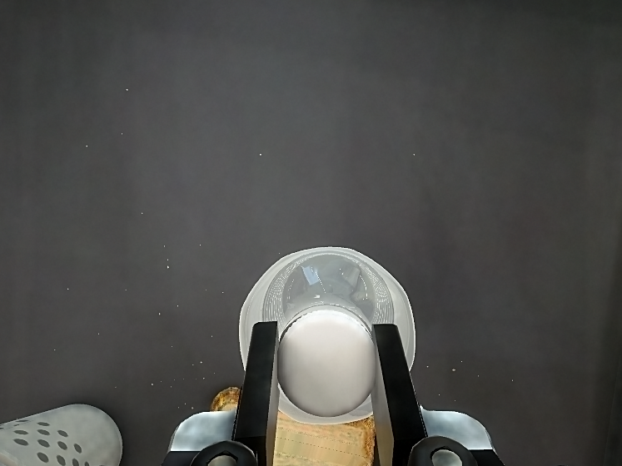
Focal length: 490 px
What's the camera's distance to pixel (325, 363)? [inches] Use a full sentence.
From where the picture was taken, pixel (325, 363) is about 4.7 inches away.
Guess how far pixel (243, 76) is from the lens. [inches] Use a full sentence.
Along the camera's viewing axis, pixel (243, 76) is 12.7 inches out.
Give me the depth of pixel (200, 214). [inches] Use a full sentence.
The distance from the camera to pixel (200, 214) comes out to 12.6 inches.
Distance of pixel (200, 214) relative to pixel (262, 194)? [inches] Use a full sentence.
The straight-line distance between pixel (262, 194) and pixel (200, 214) is 1.7 inches.
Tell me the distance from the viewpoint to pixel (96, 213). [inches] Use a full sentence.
The photo places pixel (96, 213) at a depth of 12.6 inches.
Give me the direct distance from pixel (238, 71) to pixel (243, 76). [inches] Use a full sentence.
The distance of pixel (238, 71) from pixel (243, 76) is about 0.2 inches.
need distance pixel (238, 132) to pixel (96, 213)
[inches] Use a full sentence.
The distance from pixel (238, 132) to pixel (96, 213) is 4.2 inches.
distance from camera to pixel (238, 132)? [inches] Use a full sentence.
From the look of it, pixel (238, 132) is 12.6 inches from the camera.
